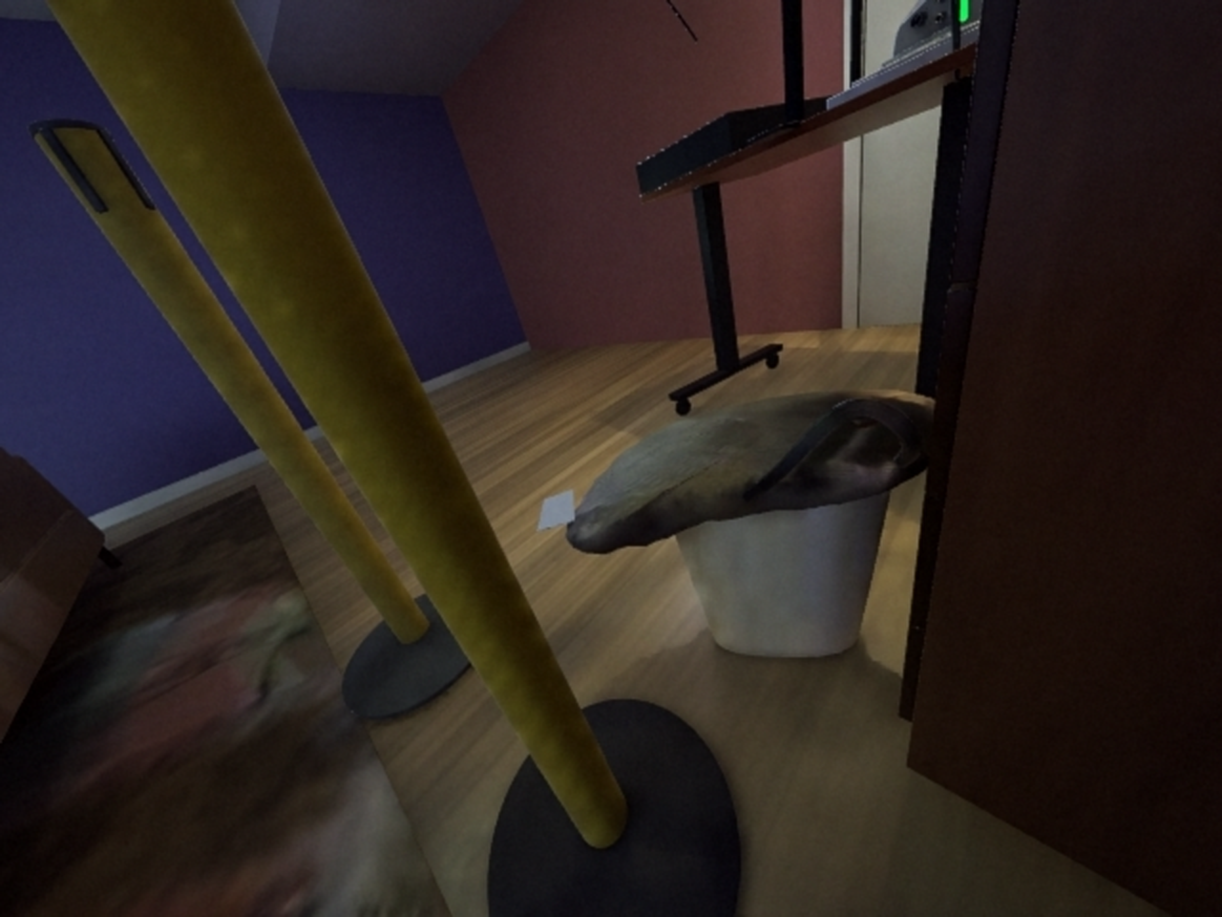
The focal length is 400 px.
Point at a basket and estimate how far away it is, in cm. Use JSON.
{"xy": [799, 524], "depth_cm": 54.7}
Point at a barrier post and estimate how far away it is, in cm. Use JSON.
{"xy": [598, 839], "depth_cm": 49.7}
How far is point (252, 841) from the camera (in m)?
0.662
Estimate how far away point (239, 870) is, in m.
0.630
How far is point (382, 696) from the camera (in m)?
0.819
